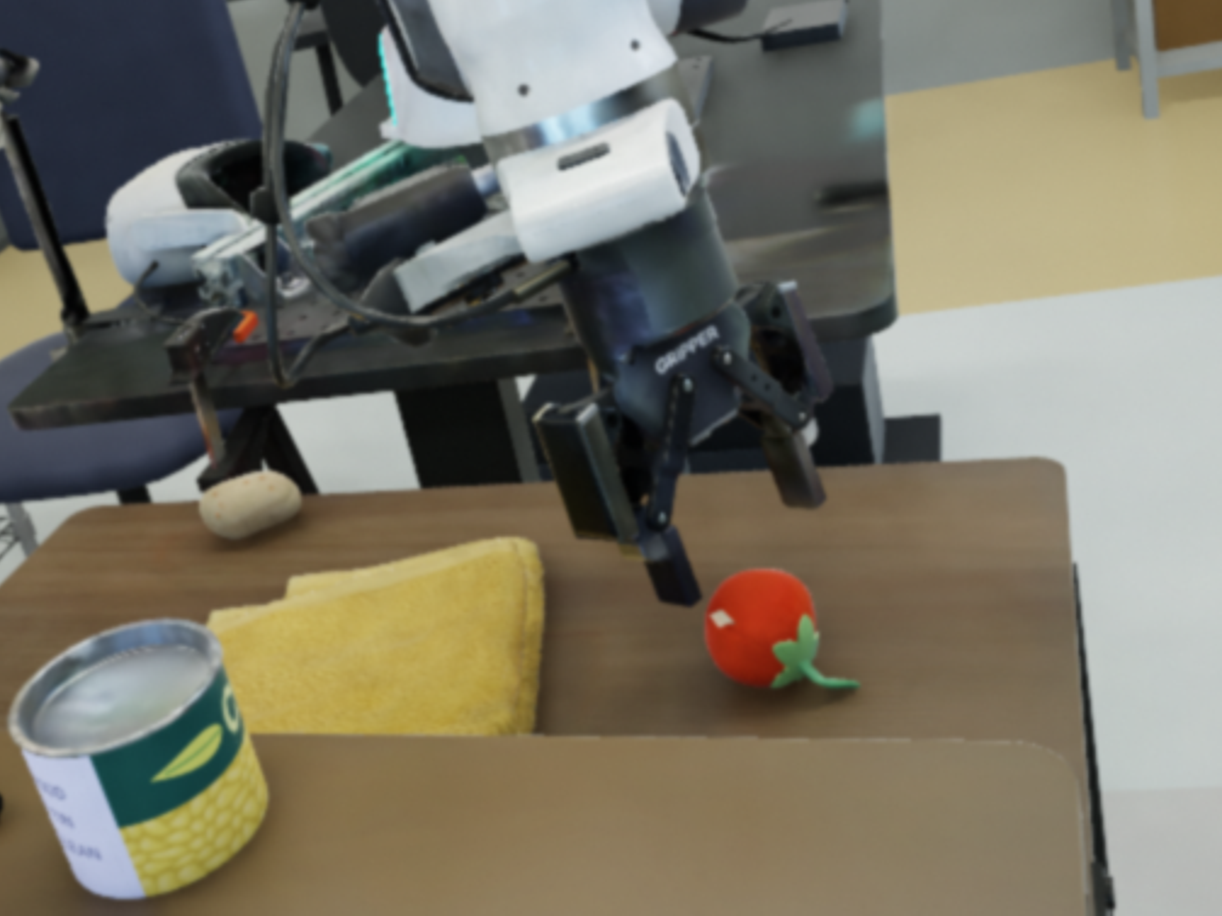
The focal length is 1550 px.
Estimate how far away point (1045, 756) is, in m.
0.433
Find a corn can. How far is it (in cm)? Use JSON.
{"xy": [161, 732], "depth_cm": 44.6}
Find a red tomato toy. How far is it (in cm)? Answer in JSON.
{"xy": [759, 652], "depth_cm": 67.4}
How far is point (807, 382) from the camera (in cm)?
70.9
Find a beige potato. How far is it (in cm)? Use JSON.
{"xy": [263, 506], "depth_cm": 93.2}
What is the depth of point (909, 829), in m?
0.419
